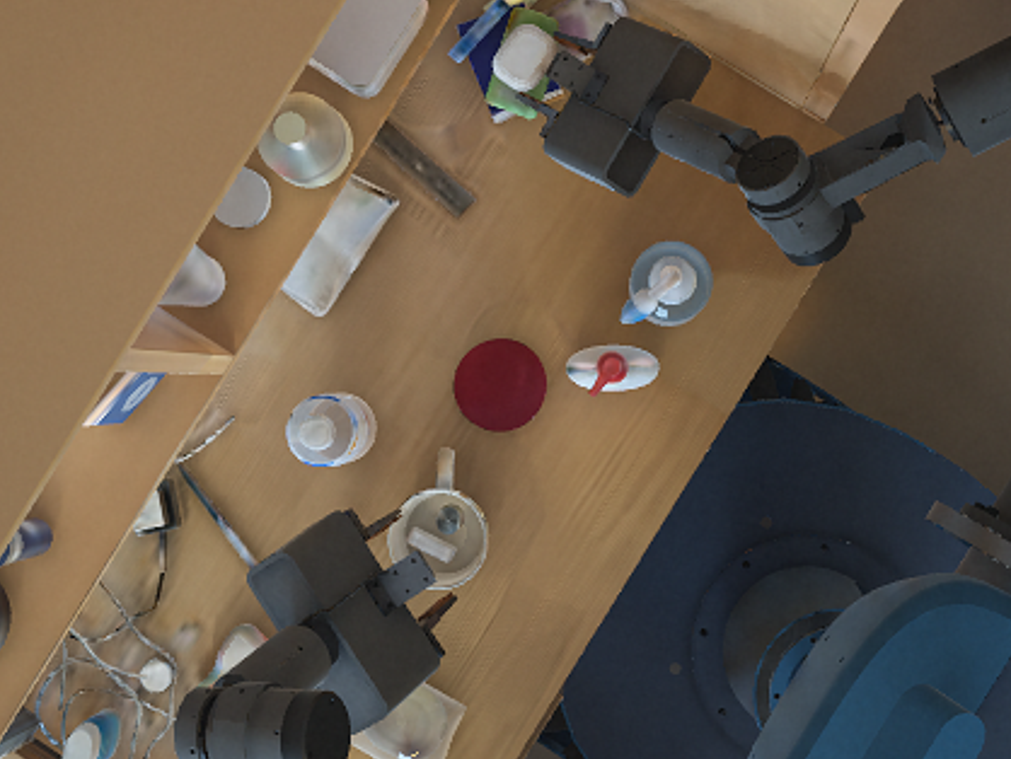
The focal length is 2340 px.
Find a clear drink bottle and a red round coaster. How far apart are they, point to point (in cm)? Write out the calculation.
Clear drink bottle: at (349, 433), depth: about 195.1 cm
Red round coaster: at (499, 387), depth: about 210.8 cm
Offset across the image: about 13.6 cm
Depth offset = 210.8 - 195.1 = 15.7 cm
Straight-line distance = sqrt(offset across the image^2 + depth offset^2) = sqrt(13.6^2 + 15.7^2) = 20.8 cm
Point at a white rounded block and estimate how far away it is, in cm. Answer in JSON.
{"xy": [530, 59], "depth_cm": 206.6}
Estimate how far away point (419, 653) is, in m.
1.684
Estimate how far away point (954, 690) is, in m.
1.617
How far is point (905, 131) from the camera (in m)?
1.835
